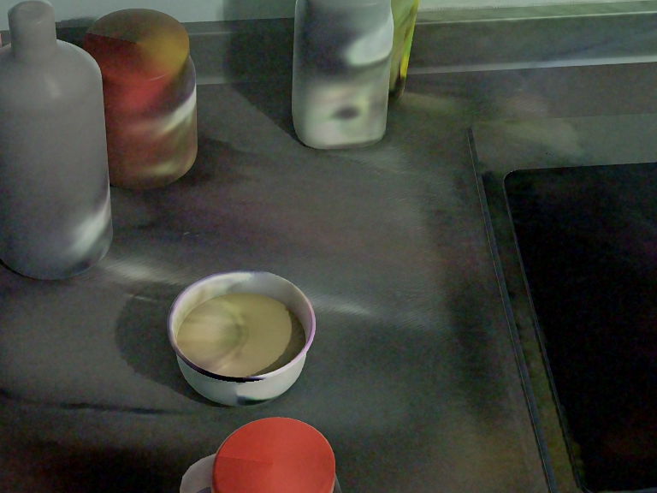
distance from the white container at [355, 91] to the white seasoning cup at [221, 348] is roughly 29 cm
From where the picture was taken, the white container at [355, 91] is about 169 cm away.
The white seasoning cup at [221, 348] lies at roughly 154 cm from the camera.
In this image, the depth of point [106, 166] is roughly 159 cm.
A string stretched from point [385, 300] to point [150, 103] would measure 25 cm.
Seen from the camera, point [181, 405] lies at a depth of 154 cm.
